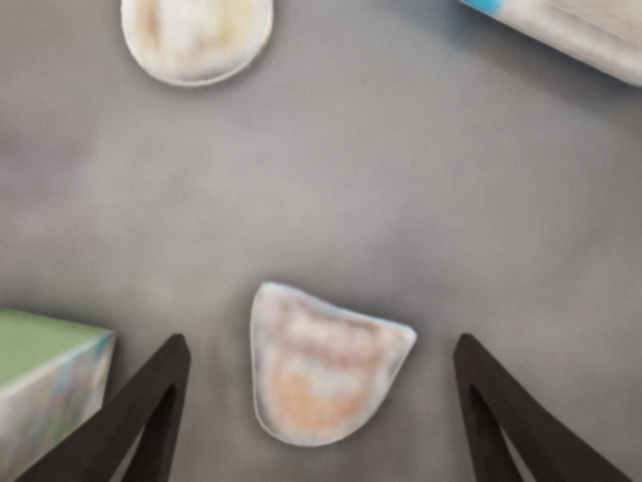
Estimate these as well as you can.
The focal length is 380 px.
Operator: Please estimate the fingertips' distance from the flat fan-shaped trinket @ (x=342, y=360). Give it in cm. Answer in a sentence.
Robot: I'd put it at 2.6 cm.
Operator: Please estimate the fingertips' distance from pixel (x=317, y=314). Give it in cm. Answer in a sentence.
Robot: I'd put it at 2.1 cm.
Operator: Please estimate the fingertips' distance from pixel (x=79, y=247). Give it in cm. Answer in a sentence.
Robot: I'd put it at 10.5 cm.
